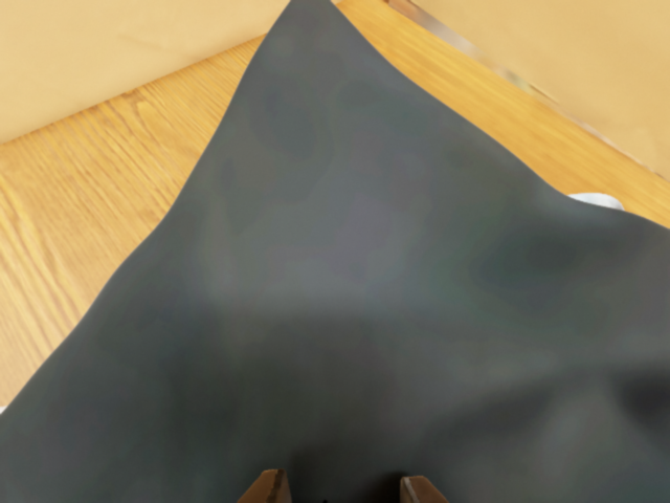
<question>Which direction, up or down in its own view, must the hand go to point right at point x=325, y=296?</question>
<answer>In the wrist camera frame, the gripper points at point x=325, y=296 by going up.</answer>
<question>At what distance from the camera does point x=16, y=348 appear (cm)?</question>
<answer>From where the picture was taken, point x=16, y=348 is about 26.2 cm away.</answer>
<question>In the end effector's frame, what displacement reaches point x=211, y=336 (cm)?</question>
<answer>Relative to the gripper's fingertips, point x=211, y=336 is positioned 3.2 cm left, 2.3 cm up and 2.9 cm forward.</answer>
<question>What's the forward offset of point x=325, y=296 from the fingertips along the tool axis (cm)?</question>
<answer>Measured along the approach axis, the fingertips are short of point x=325, y=296 by 2.8 cm.</answer>
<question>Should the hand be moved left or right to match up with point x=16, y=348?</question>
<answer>To bring the tool in line with point x=16, y=348, nudge it left.</answer>
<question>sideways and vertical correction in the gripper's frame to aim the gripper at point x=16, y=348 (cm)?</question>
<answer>The sideways and vertical offset from the gripper's axis to point x=16, y=348 is 19.3 cm left and 5.2 cm down.</answer>
